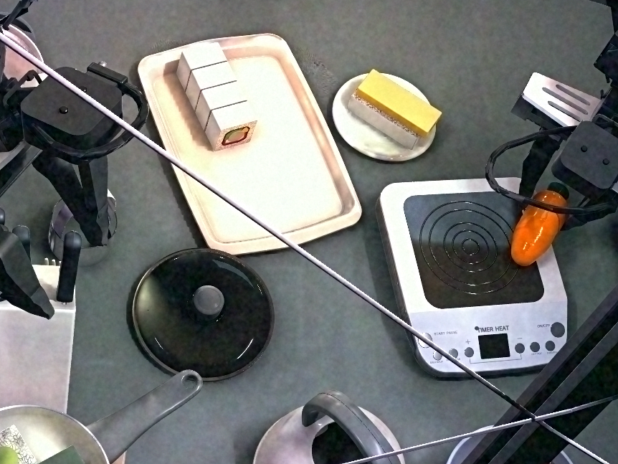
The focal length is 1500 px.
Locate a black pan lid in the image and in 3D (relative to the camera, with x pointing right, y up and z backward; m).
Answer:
(199, 312), at (-0.090, -0.066, -1.243)

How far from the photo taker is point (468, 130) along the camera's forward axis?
4.734 feet

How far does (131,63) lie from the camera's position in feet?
4.57

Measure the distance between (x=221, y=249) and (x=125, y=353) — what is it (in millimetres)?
127

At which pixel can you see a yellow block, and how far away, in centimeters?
(414, 111), 138.8 centimeters

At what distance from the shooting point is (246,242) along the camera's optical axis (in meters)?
1.31

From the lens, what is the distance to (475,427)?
1287mm

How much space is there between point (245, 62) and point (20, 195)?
0.851ft

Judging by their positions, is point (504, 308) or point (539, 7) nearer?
point (504, 308)

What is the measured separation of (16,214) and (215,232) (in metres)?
0.17

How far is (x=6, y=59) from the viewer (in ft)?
4.41

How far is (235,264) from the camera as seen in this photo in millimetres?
1288

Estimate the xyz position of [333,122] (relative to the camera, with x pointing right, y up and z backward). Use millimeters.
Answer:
(23, 102, -1411)

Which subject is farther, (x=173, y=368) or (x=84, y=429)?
(x=173, y=368)

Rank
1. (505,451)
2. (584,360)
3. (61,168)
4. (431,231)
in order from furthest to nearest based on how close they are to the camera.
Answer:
(431,231), (61,168), (505,451), (584,360)

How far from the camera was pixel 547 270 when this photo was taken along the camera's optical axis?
1.34 m

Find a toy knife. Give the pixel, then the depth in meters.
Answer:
(64,280), 1.099 meters

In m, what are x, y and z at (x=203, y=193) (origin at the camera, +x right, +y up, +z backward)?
(-0.094, 0.034, -1.338)

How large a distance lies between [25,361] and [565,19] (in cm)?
71.0

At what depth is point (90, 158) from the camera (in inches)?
33.22
